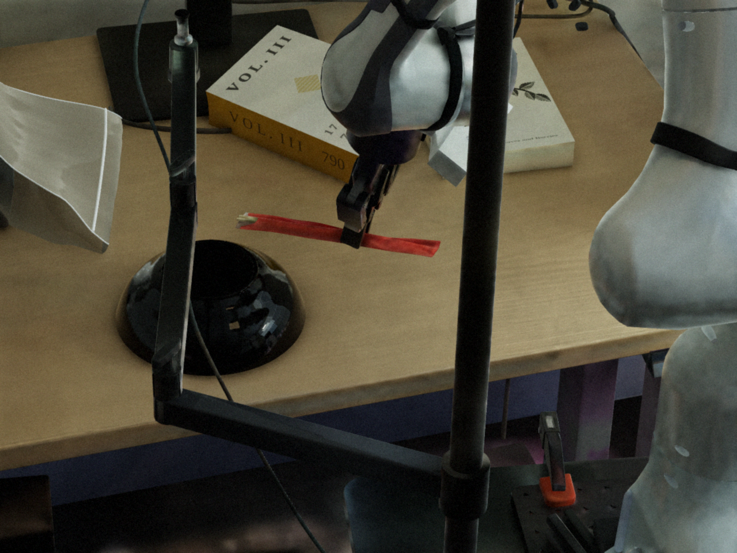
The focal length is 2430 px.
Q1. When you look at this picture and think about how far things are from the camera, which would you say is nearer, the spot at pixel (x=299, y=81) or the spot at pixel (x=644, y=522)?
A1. spot at pixel (x=644, y=522)

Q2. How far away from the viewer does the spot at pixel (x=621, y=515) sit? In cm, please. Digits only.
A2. 208

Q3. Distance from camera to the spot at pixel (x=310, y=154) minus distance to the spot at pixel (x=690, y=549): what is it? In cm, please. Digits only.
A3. 77

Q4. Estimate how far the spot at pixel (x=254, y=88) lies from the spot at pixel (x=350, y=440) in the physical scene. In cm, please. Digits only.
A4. 97

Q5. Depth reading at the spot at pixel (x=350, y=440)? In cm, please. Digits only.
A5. 191

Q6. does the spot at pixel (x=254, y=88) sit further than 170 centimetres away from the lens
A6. Yes.

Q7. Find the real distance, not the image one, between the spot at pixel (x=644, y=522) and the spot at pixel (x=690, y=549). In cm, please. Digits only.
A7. 6

